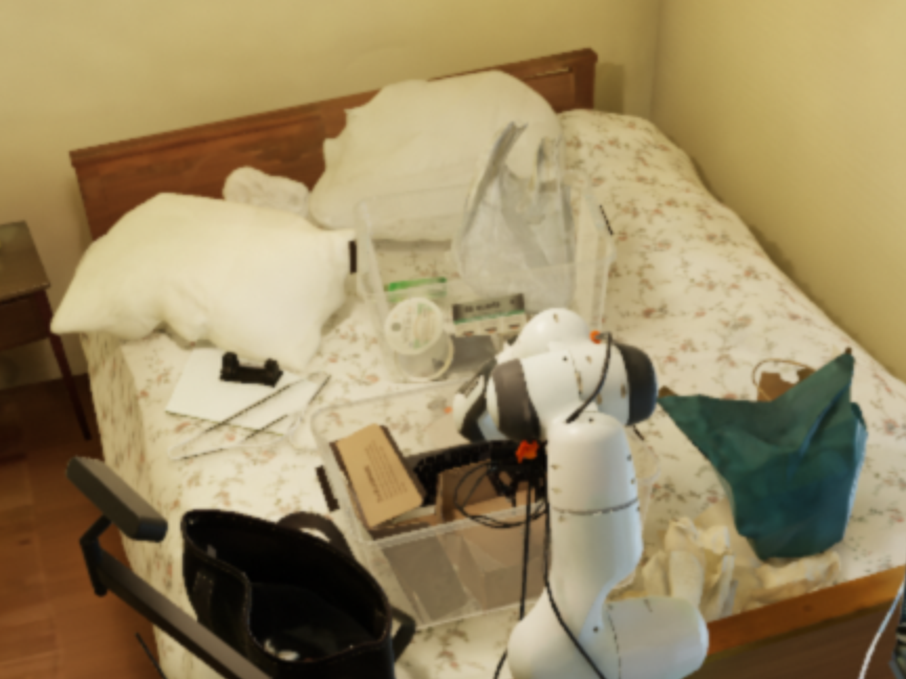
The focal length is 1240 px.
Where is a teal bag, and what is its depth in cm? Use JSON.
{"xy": [753, 445], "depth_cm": 213.9}
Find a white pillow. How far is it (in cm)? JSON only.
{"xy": [269, 273], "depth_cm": 271.8}
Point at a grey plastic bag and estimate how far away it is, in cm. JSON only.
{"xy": [533, 208], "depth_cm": 267.5}
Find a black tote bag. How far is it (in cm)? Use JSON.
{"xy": [300, 612], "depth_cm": 195.0}
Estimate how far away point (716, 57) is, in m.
3.46
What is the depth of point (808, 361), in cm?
257.2
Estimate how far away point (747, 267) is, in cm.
287.7
